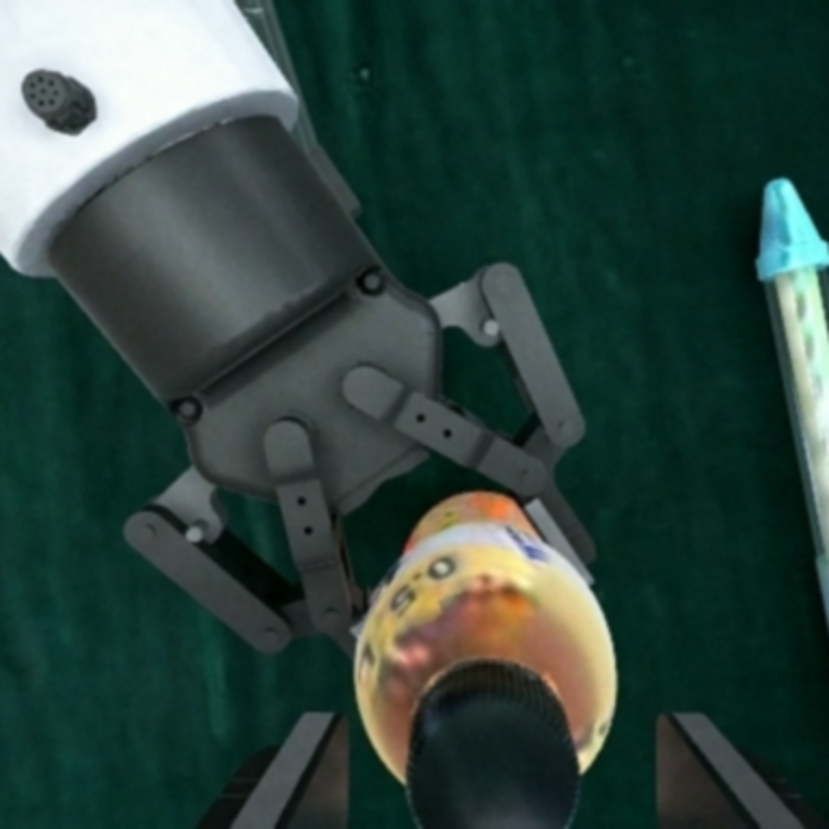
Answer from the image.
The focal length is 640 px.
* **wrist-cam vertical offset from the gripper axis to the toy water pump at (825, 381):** 3.2 inches up
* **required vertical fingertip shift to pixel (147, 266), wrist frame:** 3.8 inches up
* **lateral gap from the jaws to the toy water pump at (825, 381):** 6.0 inches to the right
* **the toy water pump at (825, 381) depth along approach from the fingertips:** 6.9 inches
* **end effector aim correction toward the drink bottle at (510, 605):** 0.1 inches to the right / 0.8 inches up
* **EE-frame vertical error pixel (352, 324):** 3.5 inches up
